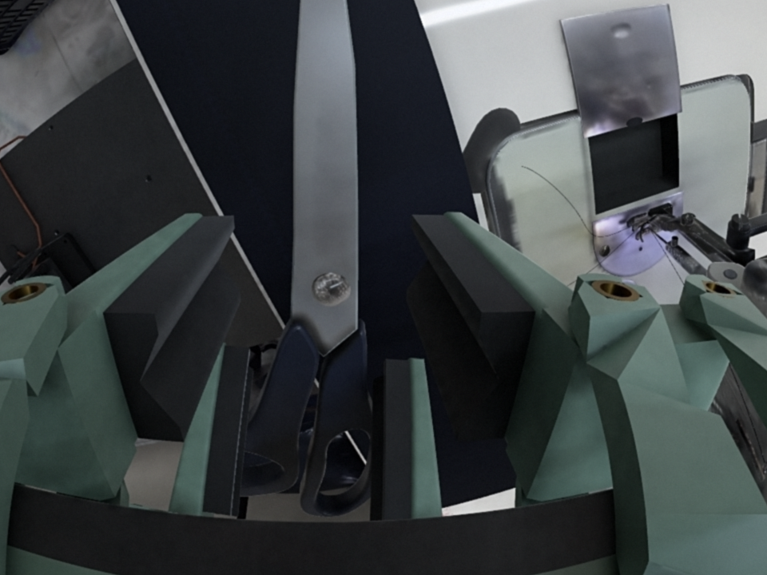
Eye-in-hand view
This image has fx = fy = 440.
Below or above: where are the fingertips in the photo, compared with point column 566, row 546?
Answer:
Above
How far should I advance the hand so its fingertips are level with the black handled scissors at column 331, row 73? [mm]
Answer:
Roughly 6 millimeters
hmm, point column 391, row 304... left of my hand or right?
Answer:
Right
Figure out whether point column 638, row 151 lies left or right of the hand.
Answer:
Right
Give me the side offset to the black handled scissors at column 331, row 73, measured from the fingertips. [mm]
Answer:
Right: 2 millimeters
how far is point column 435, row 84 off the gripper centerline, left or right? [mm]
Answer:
Right: 44 millimeters
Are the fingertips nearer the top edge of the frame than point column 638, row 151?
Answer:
No
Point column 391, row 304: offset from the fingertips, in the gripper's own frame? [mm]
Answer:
Right: 32 millimeters, down: 61 millimeters, forward: 102 millimeters
